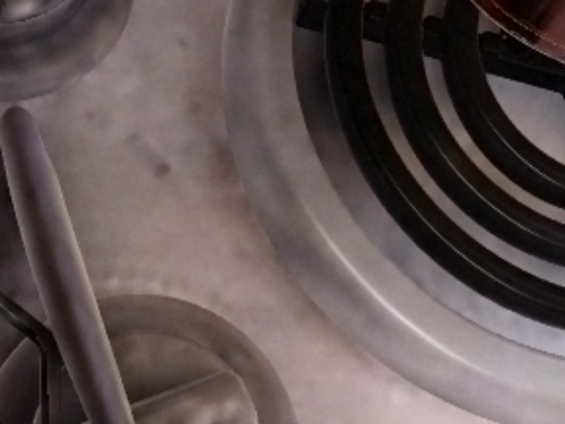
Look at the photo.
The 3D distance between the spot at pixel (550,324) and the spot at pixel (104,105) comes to 88 millimetres.
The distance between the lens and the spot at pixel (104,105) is 222 millimetres.
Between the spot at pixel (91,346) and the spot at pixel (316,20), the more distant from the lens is the spot at pixel (316,20).
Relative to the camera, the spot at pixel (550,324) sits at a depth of 211 millimetres.
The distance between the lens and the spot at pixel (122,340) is 194 millimetres.
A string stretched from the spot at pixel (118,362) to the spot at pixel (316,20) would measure 77 millimetres.
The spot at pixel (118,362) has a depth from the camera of 193 millimetres.
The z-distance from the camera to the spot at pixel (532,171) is 217 millimetres.
